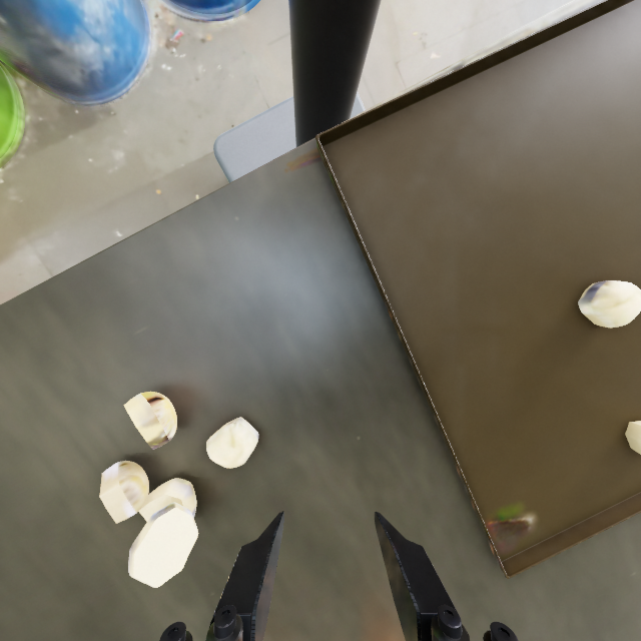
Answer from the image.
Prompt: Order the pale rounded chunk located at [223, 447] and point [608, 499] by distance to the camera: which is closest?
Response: The pale rounded chunk located at [223, 447].

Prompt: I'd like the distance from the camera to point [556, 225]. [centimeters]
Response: 21cm.

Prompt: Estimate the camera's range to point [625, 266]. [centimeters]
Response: 22cm.

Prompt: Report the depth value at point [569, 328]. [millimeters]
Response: 224mm.

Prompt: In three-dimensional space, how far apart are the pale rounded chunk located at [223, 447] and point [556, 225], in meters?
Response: 0.35m.

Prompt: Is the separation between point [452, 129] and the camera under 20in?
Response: Yep.

